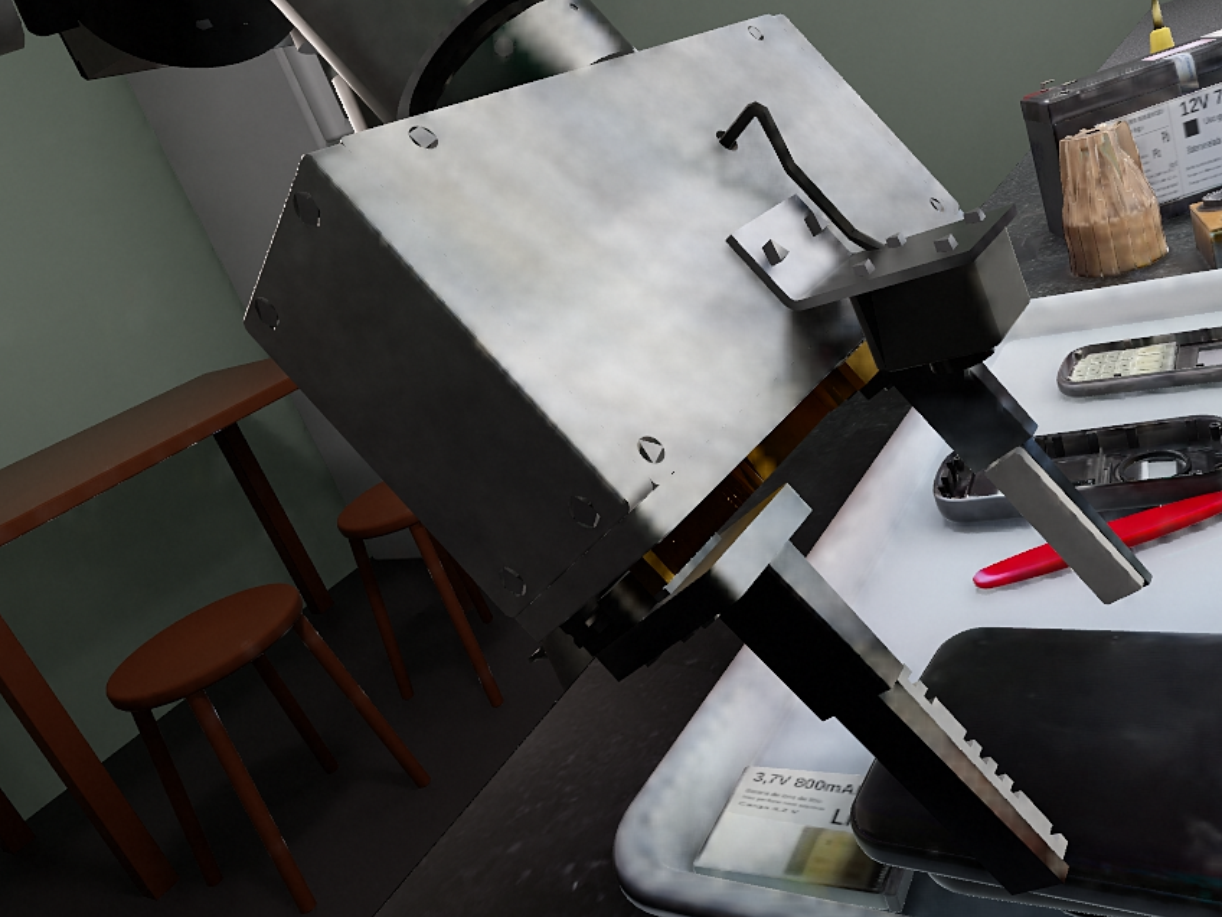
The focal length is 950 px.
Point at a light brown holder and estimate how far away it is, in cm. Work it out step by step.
Position in the image: (1104, 176)
Edges: (1091, 130), (1122, 273)
Size in the image = √((1122 − 1091)² + (273 − 130)²) = 146 px
True size ≈ 8.3 cm
Distance = focal length × true size / size in the image = 950 × 8.3 / 146 = 54.0 cm
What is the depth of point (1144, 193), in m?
0.541
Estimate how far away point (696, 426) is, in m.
0.146
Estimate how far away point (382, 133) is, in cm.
14.1
